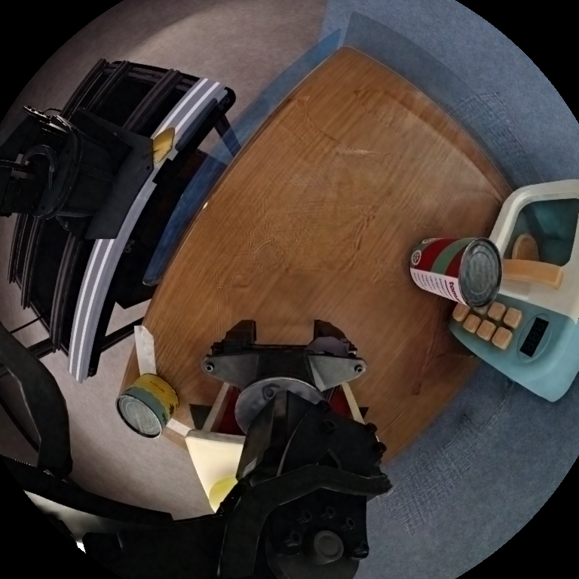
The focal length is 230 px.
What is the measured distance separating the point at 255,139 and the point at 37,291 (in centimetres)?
50.8

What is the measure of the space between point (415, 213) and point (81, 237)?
392mm

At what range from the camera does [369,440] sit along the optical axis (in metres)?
0.067

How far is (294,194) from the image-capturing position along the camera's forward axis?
8.00 inches

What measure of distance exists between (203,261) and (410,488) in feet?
1.276

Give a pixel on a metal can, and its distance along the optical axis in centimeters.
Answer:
(156, 409), 19.4 centimeters

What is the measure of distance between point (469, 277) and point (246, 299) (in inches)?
7.80

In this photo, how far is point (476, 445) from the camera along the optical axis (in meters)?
0.164

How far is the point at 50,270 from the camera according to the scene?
0.840 feet

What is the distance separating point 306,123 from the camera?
0.189 metres

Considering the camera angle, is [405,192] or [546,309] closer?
[546,309]

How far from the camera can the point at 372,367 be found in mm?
233

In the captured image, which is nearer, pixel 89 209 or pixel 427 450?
pixel 89 209

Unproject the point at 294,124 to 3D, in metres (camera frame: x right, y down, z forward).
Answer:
(0.005, -0.165, 0.190)

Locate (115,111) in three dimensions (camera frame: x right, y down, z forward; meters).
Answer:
(-0.279, -0.285, 0.213)

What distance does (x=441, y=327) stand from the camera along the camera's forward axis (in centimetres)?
22.6

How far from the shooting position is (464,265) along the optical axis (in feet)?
0.447

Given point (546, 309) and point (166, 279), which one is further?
point (166, 279)
